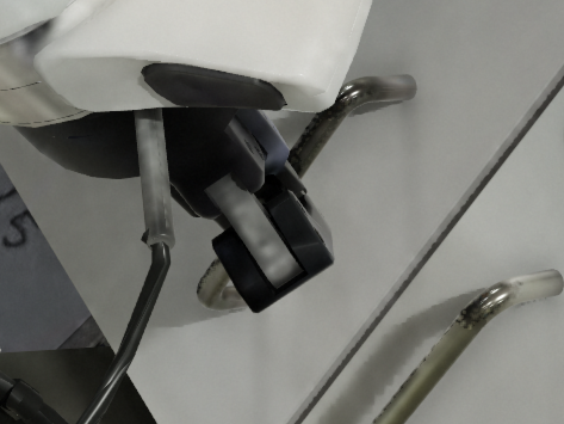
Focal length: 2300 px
> How far apart are the spot at <411, 395> and the spot at <386, 109> in real space, point to point?
around 0.09 meters
> How far apart are the spot at <79, 145> and the spot at <54, 256> in real space, point to point?
around 0.70 meters
> How far apart are the spot at <180, 418> and the spot at <33, 268> in real space, point to point?
around 0.50 meters
